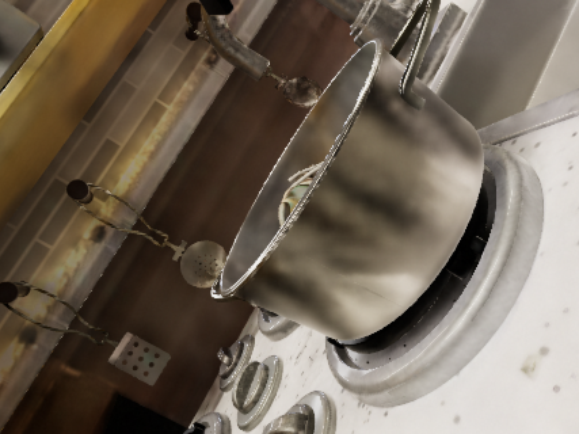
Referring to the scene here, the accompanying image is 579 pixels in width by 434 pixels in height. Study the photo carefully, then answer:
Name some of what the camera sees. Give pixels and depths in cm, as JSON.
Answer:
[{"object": "stove knob", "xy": [235, 354], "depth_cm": 39.4}, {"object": "hanging utensil", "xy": [198, 247], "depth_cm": 41.1}, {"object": "silver pot", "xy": [392, 129], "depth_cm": 15.3}]

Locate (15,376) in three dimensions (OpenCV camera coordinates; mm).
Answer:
(-232, 135, 384)

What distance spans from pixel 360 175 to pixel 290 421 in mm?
132

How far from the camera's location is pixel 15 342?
0.386m

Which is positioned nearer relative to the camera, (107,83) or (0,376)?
(0,376)

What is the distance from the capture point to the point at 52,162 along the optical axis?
0.407 m

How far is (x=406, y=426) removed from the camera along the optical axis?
0.171m

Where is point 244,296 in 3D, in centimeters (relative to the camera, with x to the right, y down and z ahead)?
(-1.8, 3.2, 18.1)

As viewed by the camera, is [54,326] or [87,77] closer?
[87,77]

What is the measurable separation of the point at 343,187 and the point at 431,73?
0.263 metres

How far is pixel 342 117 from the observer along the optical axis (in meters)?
0.252

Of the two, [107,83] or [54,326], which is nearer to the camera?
[54,326]

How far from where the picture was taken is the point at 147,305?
1.447ft

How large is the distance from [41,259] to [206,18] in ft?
0.822

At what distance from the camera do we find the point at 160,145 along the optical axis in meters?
0.436

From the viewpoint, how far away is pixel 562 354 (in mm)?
130

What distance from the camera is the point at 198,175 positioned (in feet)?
1.532

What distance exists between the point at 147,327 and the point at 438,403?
1.111 ft
